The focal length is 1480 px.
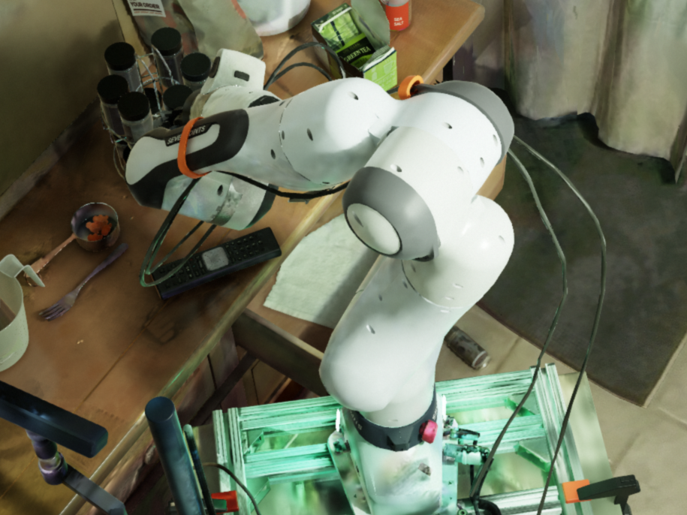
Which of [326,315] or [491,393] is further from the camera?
[326,315]

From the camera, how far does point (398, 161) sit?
1490 millimetres

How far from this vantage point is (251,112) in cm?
166.4

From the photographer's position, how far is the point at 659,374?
3.066m

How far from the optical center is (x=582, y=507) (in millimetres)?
2053

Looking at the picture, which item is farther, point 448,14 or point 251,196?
point 448,14

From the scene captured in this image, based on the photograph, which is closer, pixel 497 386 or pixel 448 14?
pixel 497 386

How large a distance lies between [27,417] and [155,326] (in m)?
0.375

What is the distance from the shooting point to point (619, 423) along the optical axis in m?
3.019

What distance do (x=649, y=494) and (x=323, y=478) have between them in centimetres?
103.5

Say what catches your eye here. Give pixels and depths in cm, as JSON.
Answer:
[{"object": "black remote control", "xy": [244, 256], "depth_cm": 218.3}, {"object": "metal container", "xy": [105, 242], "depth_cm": 221.4}]

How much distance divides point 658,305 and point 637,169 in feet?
1.178

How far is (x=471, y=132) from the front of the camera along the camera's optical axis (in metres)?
1.521

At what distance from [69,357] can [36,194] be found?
299mm

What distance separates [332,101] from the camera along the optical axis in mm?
1543

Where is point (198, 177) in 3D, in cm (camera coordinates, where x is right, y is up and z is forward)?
(-16.9, 9.4, 172.7)

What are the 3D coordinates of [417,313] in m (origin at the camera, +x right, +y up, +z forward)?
(0.084, -0.063, 1.665)

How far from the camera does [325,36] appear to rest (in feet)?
7.771
